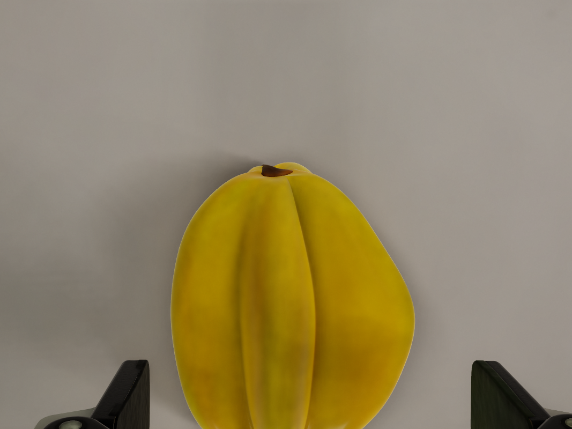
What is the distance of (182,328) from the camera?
212mm

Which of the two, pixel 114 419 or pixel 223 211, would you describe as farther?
pixel 223 211

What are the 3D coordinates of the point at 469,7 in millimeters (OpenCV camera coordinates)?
(65, -74, 246)

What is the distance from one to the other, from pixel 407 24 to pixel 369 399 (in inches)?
5.15

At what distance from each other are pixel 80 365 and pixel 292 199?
0.120 meters

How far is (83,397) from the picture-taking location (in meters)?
0.266

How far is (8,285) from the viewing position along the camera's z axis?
258mm

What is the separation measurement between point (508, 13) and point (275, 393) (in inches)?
6.15

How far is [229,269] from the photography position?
20.5 centimetres

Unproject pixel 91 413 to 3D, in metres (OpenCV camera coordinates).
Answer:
(-0.042, 0.043, 0.149)

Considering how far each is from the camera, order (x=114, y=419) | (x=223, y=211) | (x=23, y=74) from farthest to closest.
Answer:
(x=23, y=74) → (x=223, y=211) → (x=114, y=419)

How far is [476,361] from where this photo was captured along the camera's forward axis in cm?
18.0

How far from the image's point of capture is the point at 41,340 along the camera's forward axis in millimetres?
262

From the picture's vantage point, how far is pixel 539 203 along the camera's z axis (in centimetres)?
25.9

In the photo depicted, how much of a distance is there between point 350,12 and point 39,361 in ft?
0.577

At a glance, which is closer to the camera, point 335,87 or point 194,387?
point 194,387

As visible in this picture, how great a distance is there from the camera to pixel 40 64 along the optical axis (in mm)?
244
